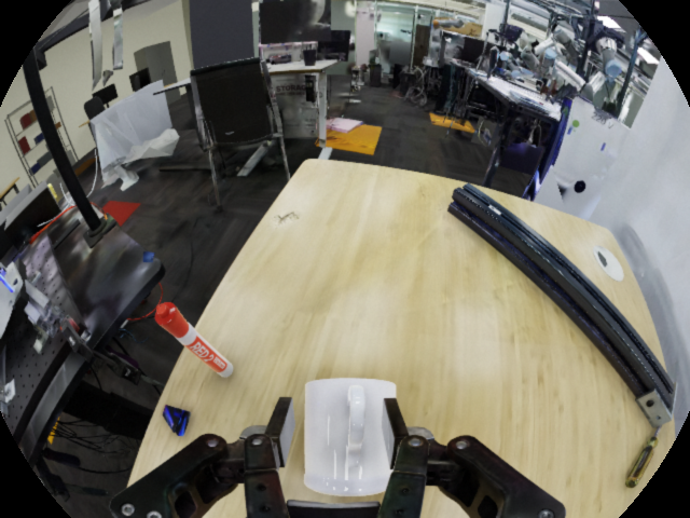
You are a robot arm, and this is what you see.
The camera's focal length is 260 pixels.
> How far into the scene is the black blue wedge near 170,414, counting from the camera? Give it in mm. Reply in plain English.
Around 181 mm.
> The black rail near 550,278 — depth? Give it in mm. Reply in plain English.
Estimated at 283 mm.
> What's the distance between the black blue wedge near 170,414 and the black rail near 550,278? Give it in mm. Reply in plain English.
Best guess: 484 mm.
